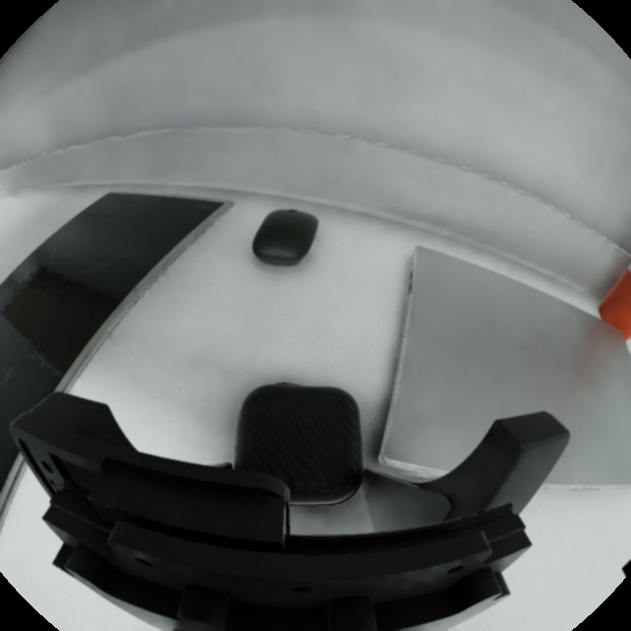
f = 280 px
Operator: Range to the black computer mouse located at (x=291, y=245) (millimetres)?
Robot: 262
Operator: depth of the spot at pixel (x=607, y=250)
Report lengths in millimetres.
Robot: 256
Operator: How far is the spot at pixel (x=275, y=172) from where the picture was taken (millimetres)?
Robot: 368
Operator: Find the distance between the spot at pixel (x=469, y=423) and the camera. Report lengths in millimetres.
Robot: 159
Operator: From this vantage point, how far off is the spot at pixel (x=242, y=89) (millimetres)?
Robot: 293
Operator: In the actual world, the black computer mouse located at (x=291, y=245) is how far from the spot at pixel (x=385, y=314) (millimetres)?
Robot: 110
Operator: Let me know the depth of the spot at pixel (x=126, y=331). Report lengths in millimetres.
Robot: 211
